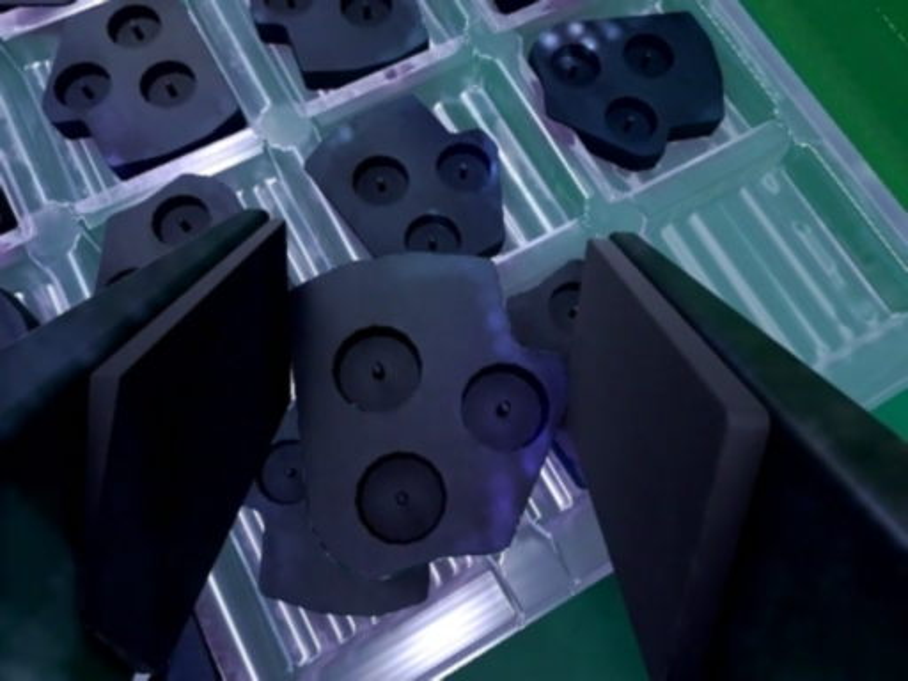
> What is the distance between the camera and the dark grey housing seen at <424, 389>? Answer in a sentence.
The estimated depth of the dark grey housing seen at <424, 389> from the camera is 99 millimeters.
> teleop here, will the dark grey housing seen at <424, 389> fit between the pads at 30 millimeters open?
No.
